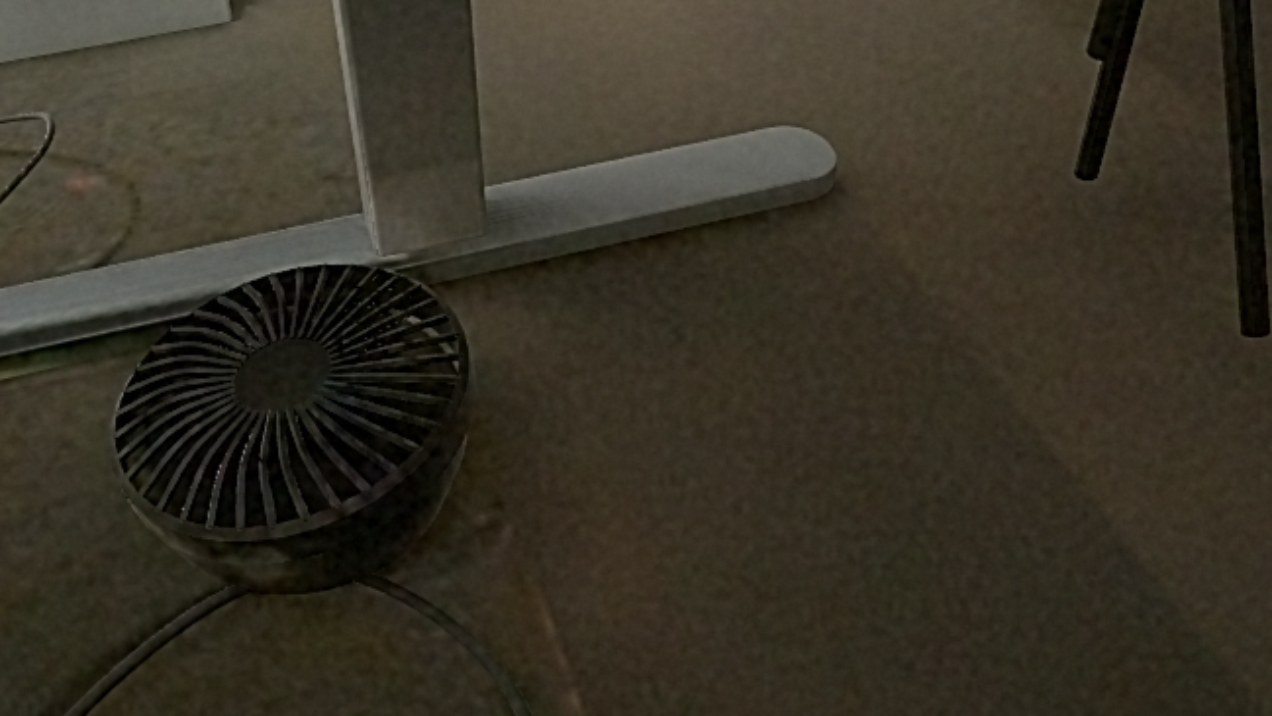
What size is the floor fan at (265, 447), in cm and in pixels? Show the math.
True span ≈ 19.6 cm
Edges: (133, 509), (470, 353)
Apparent span = √((470 − 133)² + (509 − 353)²) = 371 px
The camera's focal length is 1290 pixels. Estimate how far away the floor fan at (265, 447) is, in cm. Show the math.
Distance = focal length × true span ÷ apparent span = 1290 × 19.6 ÷ 371 = 68.2 cm
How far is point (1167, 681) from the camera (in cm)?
64.4
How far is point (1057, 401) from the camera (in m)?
0.794
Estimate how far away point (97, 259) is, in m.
0.948
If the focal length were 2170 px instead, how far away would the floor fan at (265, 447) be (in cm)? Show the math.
Distance = focal length × true span ÷ apparent span = 2170 × 19.6 ÷ 371 = 114.6 cm
